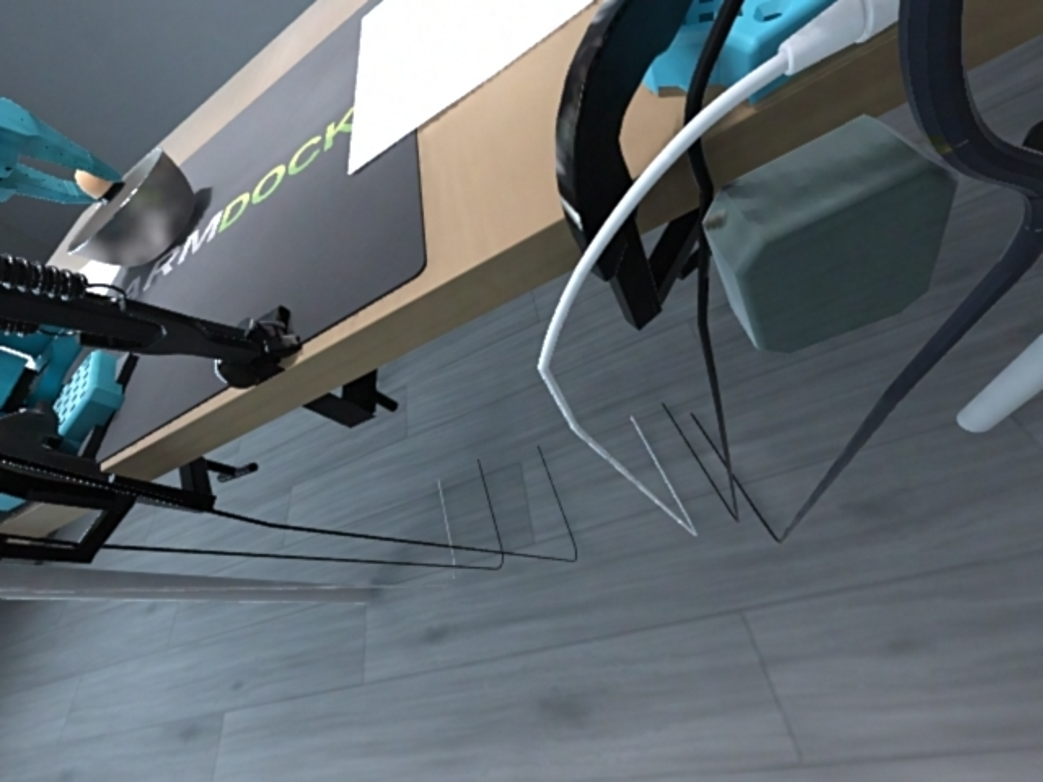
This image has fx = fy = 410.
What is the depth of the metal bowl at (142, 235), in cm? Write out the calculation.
Physical size: about 10.5 cm
Opposite edges: (98, 262), (182, 172)
Apparent size = sqrt((182 - 98)^2 + (262 - 172)^2) = 123 px
Distance = focal length * physical size / apparent size = 410 * 10.5 / 123 = 35.0 cm
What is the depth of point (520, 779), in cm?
69.8
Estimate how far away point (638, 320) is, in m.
0.174
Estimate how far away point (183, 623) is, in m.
1.270
